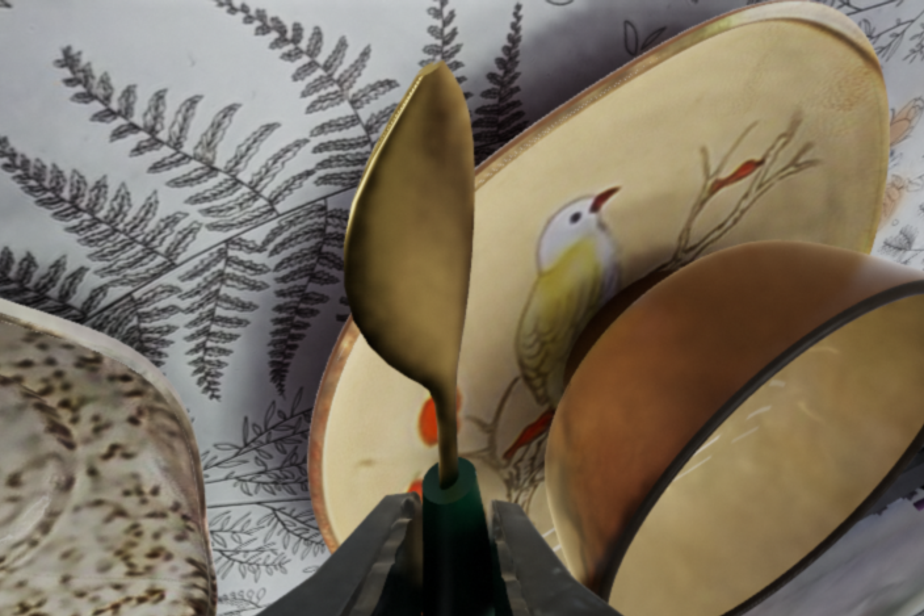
> Robot, how far are your fingertips from the bowl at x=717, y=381 in metres? No need to be exact.
0.08 meters.
